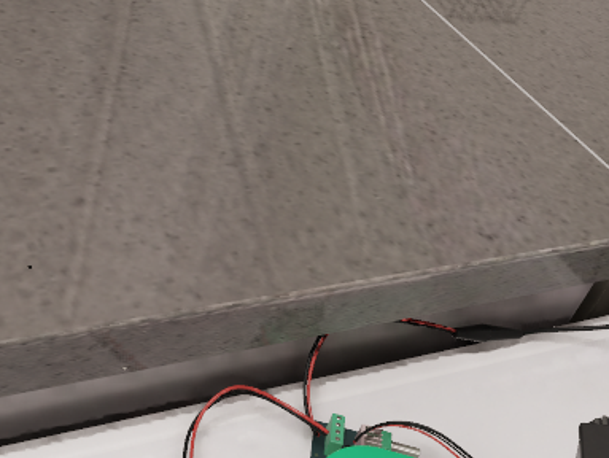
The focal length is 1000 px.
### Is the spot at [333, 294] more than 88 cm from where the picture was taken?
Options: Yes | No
No

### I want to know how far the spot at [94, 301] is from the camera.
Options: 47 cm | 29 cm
47 cm

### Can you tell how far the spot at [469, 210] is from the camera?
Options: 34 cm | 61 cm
61 cm

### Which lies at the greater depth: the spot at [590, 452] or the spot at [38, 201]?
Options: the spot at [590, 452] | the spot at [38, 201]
the spot at [38, 201]

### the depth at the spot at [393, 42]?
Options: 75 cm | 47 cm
75 cm

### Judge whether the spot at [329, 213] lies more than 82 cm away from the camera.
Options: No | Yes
No

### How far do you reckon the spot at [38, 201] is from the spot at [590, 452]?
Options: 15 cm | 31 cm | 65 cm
31 cm

